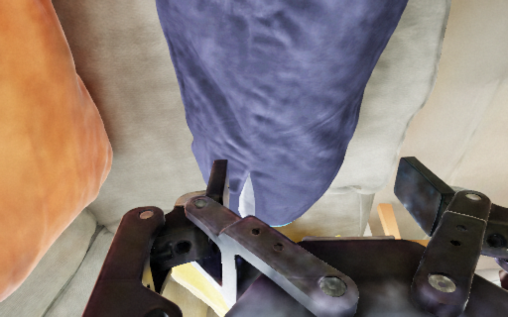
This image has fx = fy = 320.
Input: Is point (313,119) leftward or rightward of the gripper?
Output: right
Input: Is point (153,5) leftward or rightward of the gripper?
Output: left
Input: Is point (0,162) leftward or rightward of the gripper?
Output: left
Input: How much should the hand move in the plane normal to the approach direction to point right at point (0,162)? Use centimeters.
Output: 21.5 cm left, then 2.6 cm down
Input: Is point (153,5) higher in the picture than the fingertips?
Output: yes
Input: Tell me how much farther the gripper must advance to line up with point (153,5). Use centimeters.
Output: ~19.1 cm
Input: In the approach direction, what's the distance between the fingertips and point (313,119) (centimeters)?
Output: ~9.1 cm
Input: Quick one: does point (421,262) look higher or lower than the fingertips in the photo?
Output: lower
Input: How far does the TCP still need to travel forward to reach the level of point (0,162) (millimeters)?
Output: ~59 mm
